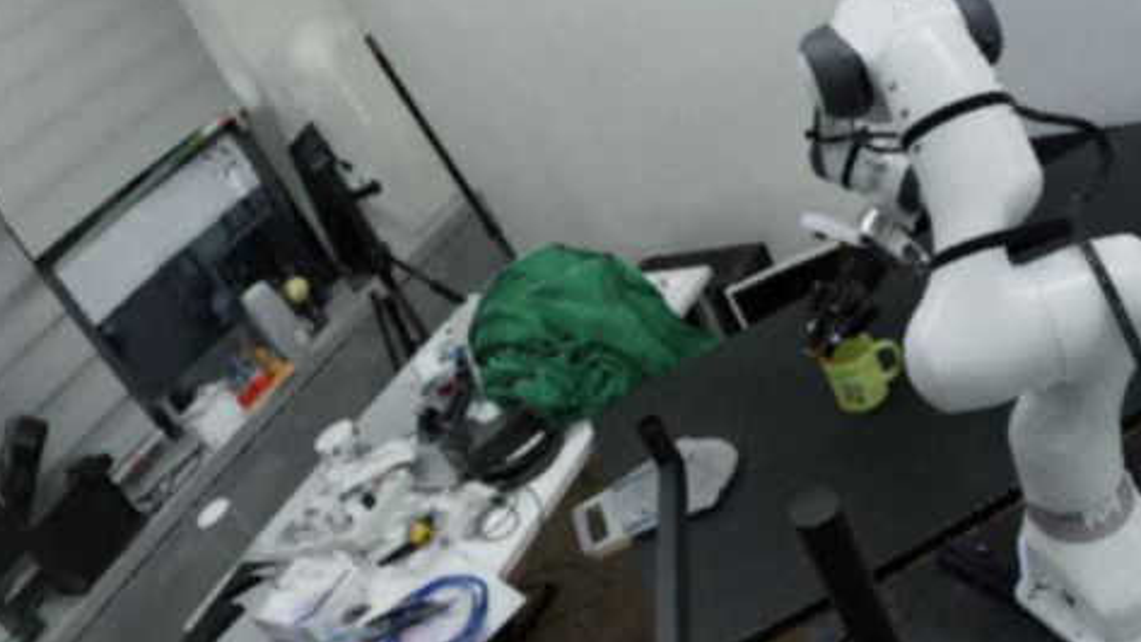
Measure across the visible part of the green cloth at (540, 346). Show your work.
Real size ≈ 42.4 cm
Endpoints: (480, 384), (648, 282)
Size in the image = √((648 - 480)² + (384 - 282)²) = 197 px
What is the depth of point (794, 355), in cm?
163.8
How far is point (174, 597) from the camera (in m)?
2.242
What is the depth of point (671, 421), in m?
1.646
